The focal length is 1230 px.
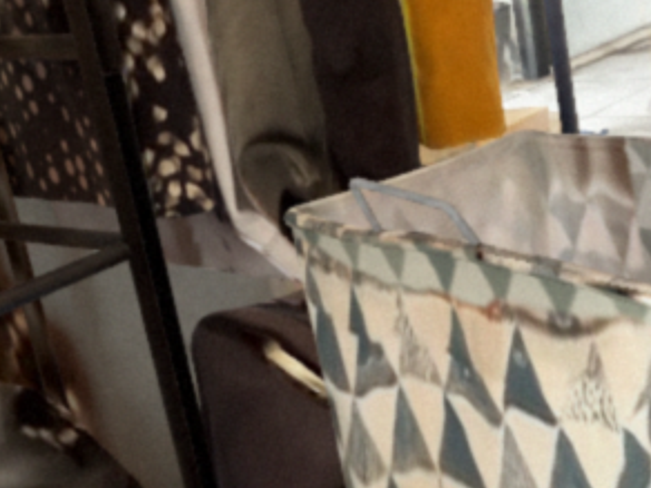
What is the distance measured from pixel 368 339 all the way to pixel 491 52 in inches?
18.43

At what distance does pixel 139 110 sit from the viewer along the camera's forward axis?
1060 mm

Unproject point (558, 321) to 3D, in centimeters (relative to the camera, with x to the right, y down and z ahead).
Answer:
(12.7, 4.3, 67.1)

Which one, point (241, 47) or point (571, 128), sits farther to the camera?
point (571, 128)

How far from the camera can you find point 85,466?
122.3cm

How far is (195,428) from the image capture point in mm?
1119

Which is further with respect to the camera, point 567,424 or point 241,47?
point 241,47

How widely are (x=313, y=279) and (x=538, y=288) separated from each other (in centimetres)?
23.2

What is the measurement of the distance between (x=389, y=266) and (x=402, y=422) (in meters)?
0.12

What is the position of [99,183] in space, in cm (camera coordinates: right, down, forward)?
(-21.3, -5.6, 115.0)

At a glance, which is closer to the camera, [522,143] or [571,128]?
[522,143]

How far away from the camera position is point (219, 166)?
109.1 cm

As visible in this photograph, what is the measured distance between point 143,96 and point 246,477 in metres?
0.36

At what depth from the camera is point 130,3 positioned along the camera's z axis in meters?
1.04

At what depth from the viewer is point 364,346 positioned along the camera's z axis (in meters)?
0.84

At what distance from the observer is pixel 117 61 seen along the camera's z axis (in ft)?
3.36

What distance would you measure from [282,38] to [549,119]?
0.54 meters

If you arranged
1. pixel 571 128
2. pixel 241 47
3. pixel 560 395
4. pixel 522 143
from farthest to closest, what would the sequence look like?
pixel 571 128 > pixel 241 47 > pixel 522 143 > pixel 560 395

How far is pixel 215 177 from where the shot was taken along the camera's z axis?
109.5 cm

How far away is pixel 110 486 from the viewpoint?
4.003ft

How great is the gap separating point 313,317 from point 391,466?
0.394 feet

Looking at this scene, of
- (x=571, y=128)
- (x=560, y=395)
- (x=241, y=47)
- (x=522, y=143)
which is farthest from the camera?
(x=571, y=128)

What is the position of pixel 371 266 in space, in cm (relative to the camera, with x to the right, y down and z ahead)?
(3.0, 1.5, 80.3)
